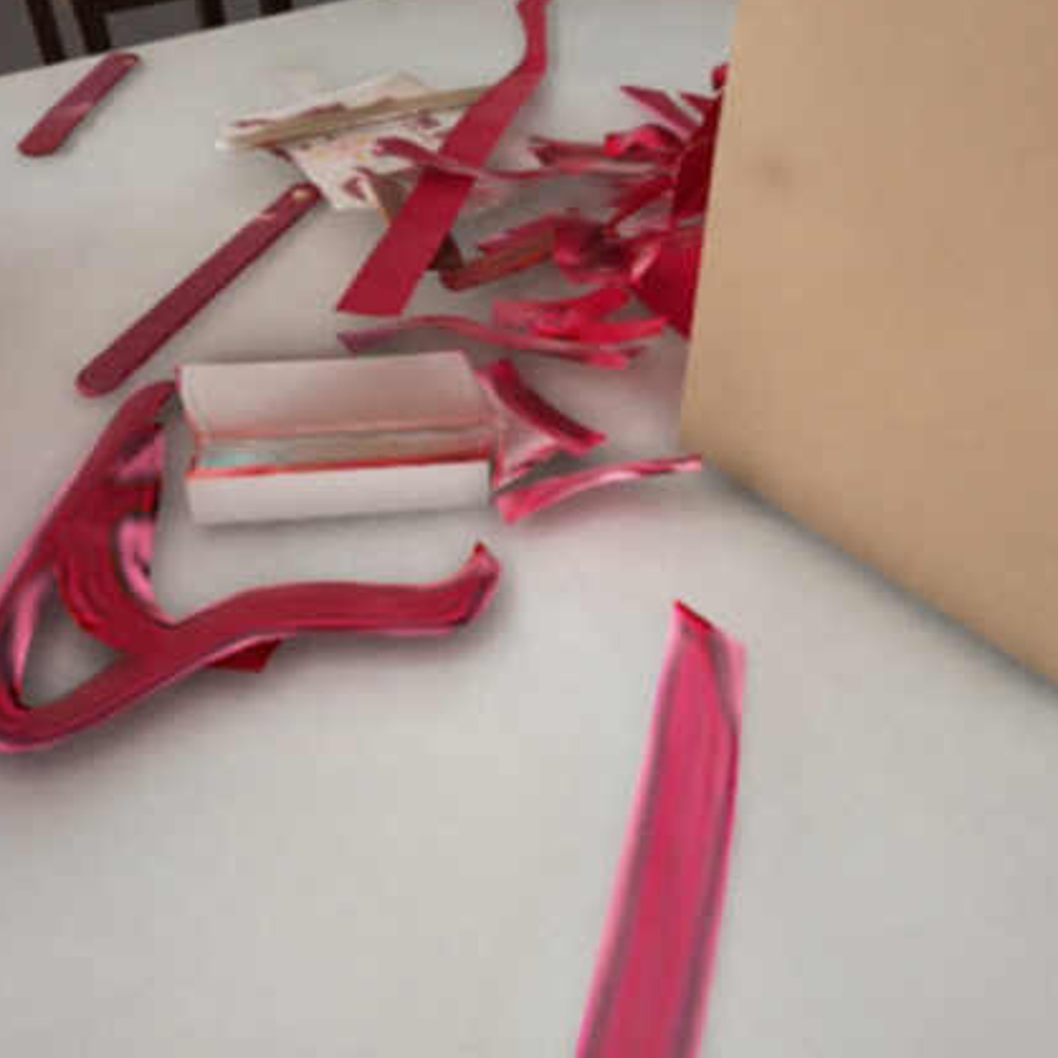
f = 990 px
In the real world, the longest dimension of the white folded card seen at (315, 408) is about 0.093 meters.
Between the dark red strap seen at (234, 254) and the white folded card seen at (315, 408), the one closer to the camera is the white folded card.
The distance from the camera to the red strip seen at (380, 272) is 0.313 meters.
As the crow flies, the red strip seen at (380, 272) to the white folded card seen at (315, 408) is 0.054 meters.
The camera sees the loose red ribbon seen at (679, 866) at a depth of 0.210 meters.
